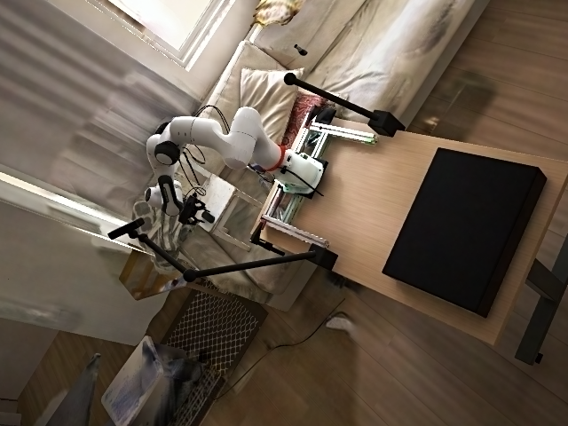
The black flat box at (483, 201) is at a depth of 1.73m.
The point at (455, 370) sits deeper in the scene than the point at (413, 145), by 0.36m.
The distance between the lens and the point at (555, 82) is 2.63m.
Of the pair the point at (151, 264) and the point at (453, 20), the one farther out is the point at (151, 264).
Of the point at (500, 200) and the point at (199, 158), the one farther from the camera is the point at (199, 158).
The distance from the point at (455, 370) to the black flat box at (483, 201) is 1.04m.
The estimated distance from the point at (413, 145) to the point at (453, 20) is 1.03m.
